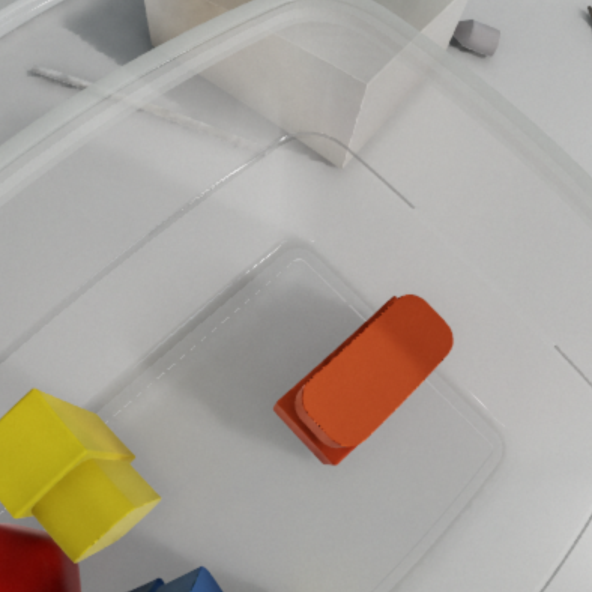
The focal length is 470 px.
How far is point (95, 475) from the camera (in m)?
0.113
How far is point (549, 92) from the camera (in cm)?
29.1
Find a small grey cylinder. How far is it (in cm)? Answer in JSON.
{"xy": [487, 41], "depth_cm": 27.8}
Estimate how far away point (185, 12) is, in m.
0.214
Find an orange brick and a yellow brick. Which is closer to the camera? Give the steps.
Orange brick: pixel (364, 368), depth ≈ 14.9 cm
Yellow brick: pixel (72, 465), depth ≈ 10.9 cm
Compare the depths: 10.9 < 14.9
Closer to the camera: yellow brick
